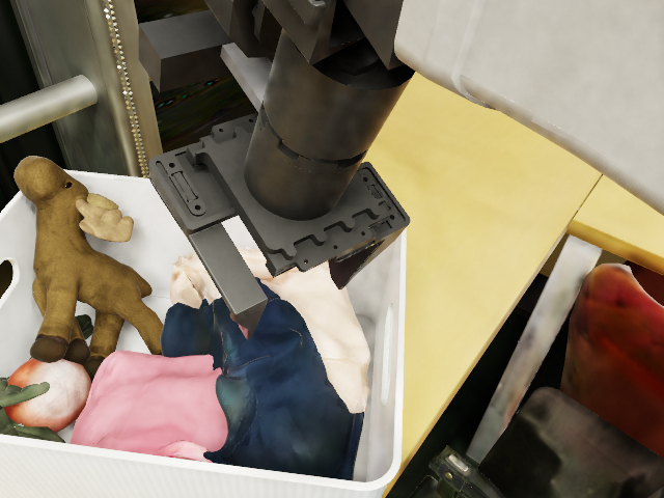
- depth to the brown plush toy at (55, 280): 534 millimetres
- depth to the point at (42, 486): 420 millimetres
- the point at (38, 473) depth (from camera): 400 millimetres
- the point at (240, 472) z-depth: 347 millimetres
- line length the point at (38, 473) to the brown plush toy at (55, 280): 196 millimetres
- the point at (308, 305) vs the point at (431, 91) farther: the point at (431, 91)
- the point at (649, 59) / the point at (240, 472) distance: 319 millimetres
